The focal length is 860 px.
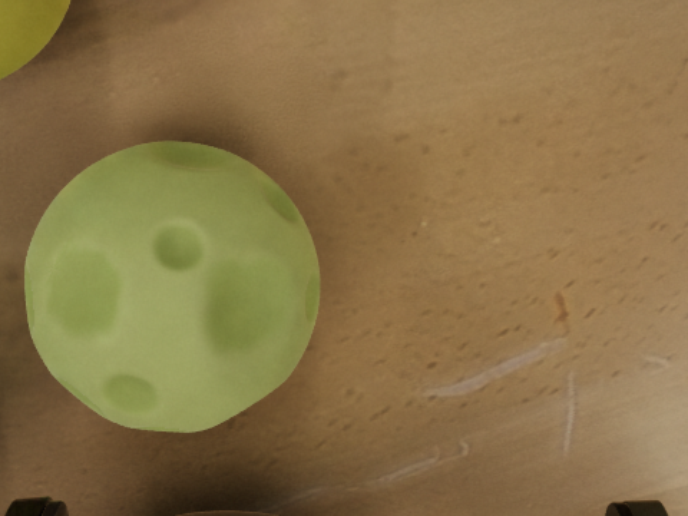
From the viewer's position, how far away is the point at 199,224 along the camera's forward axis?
6.54 inches

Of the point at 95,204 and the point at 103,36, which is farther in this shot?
the point at 103,36

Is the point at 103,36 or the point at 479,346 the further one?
the point at 479,346

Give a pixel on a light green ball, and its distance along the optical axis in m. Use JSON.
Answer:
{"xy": [221, 288], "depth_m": 0.167}

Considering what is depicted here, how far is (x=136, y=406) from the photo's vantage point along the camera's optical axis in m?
0.174

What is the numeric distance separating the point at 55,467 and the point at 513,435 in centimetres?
13.4

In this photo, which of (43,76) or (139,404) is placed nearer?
(139,404)

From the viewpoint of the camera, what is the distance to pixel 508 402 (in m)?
0.244

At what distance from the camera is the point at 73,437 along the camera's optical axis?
24.7 cm

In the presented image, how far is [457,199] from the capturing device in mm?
222

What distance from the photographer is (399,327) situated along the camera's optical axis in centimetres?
23.5

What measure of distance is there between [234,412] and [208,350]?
2.2 cm

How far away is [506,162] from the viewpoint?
0.218m

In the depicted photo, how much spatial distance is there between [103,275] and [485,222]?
0.103 meters

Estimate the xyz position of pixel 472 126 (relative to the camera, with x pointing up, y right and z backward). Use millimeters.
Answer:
(33, 32, -215)

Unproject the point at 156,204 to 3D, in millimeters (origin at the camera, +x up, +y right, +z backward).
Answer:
(10, -36, -167)

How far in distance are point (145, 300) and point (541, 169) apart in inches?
4.29

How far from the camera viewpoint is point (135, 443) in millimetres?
248
